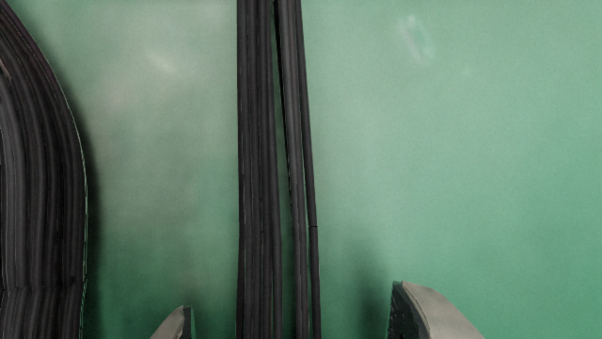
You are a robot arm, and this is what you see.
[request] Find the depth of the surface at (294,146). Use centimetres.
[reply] 9.9 centimetres from the camera.
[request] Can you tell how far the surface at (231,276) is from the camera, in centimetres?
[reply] Somewhere near 12.9 centimetres.
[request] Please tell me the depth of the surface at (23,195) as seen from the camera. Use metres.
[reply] Approximately 0.107 metres.
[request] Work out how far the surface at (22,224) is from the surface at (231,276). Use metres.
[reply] The distance is about 0.071 metres.
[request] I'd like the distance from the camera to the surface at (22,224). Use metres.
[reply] It's 0.106 metres away.
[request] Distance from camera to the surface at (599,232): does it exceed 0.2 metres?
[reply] no
